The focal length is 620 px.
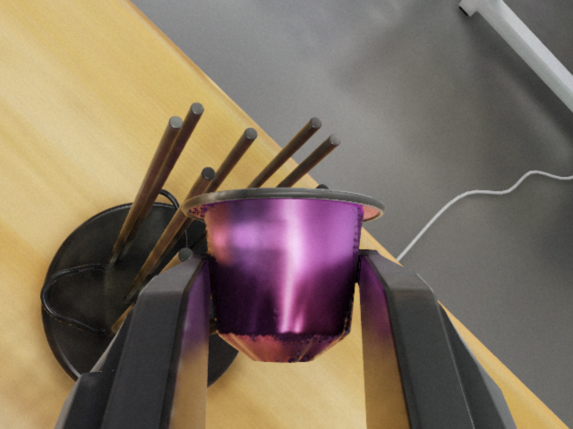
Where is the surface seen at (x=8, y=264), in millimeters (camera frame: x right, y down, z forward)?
(-143, 26, 317)

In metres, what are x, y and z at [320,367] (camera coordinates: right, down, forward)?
(0.020, 0.090, 0.363)

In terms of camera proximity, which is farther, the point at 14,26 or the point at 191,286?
the point at 14,26

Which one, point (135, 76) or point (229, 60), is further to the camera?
point (229, 60)

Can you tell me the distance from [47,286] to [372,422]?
0.24 m

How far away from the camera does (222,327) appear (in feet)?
0.34

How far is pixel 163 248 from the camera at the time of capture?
22.0cm

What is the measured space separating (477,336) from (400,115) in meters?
0.51

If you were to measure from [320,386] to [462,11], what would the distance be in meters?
1.39

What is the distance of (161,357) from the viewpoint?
73mm

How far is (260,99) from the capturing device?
1.26m

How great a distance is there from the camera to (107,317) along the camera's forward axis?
319mm

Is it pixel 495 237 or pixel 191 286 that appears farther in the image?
pixel 495 237

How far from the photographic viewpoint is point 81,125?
35.1cm

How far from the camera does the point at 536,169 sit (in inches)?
58.48

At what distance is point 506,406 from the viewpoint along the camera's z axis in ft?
0.25

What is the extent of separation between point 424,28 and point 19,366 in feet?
4.49
